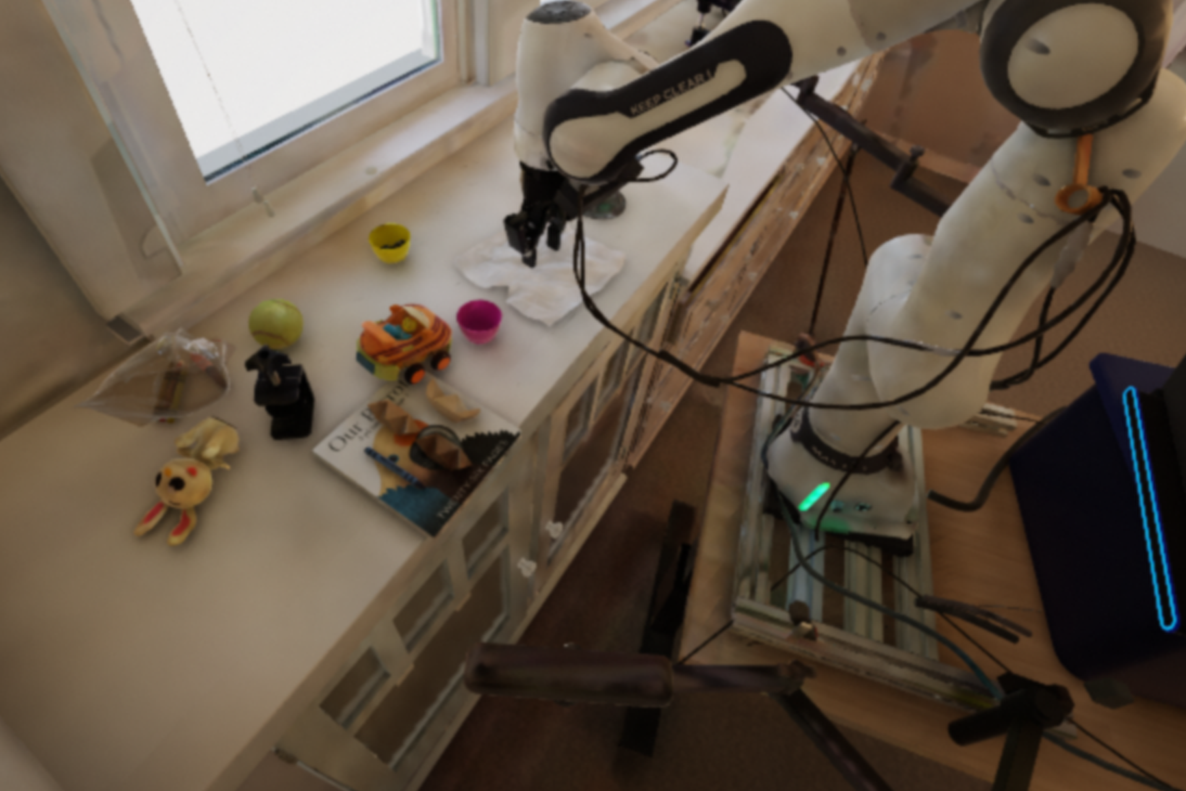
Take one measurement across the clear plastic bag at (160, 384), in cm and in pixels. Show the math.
Actual span ≈ 8.6 cm
Endpoints: (137, 353), (183, 415)
Span in pixels = √((183 − 137)² + (415 − 353)²) = 77 px
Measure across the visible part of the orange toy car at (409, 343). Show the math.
Actual span ≈ 11.7 cm
Endpoints: (358, 338), (450, 347)
Span in pixels = √((450 − 358)² + (347 − 338)²) = 92 px
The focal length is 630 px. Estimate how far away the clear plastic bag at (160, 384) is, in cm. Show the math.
Depth = focal length × actual span / span in pixels = 630 × 8.6 / 77 = 70.4 cm
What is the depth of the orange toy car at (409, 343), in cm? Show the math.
Depth = focal length × actual span / span in pixels = 630 × 11.7 / 92 = 80.1 cm
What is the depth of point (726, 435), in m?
1.058
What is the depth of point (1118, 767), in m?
0.764
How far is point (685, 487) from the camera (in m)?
1.933
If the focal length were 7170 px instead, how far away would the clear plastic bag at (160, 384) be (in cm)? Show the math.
Depth = focal length × actual span / span in pixels = 7170 × 8.6 / 77 = 800.8 cm
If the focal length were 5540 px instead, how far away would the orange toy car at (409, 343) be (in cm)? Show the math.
Depth = focal length × actual span / span in pixels = 5540 × 11.7 / 92 = 704.5 cm
